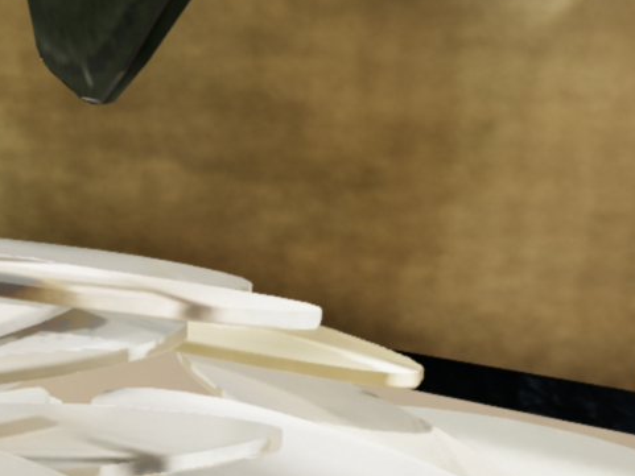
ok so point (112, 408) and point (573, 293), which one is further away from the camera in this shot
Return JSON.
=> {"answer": "point (573, 293)"}
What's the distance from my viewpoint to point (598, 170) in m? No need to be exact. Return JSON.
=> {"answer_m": 0.21}
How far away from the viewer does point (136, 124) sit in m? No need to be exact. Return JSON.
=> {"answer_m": 0.23}
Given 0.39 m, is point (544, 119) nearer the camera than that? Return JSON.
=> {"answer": true}
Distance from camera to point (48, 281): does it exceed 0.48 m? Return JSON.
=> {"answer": false}
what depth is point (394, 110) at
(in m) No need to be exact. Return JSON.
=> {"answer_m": 0.22}
